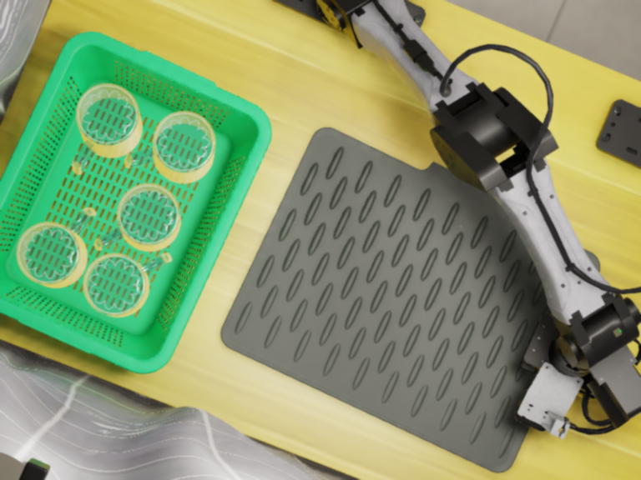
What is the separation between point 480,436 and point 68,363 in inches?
20.37

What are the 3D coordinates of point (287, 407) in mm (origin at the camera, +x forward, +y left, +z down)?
(2014, 41, 207)

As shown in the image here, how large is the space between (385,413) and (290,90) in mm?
419

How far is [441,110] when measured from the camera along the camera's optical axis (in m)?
1.76

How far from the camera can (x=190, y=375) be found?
2.00 m

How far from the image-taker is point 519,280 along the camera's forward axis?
204.6cm

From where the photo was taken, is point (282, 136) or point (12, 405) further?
point (282, 136)

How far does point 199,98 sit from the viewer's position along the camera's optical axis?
6.363 ft

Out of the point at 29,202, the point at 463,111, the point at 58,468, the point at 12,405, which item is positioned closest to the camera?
the point at 58,468

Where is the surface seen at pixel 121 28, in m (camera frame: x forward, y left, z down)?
(2.016, 0.246, -0.262)

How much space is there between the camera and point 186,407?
6.240 ft

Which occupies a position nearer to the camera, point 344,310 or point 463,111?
point 463,111

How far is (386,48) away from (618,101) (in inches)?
14.54

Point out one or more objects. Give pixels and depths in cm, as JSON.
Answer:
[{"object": "clear beer glass", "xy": [184, 145], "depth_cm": 187.8}, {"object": "green plastic basket", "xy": [83, 57], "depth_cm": 193.6}]

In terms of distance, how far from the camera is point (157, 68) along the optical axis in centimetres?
191.7

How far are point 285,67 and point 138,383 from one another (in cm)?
43.3

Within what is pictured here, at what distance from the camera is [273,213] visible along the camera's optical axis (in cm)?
202.3

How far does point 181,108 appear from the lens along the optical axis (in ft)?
6.54
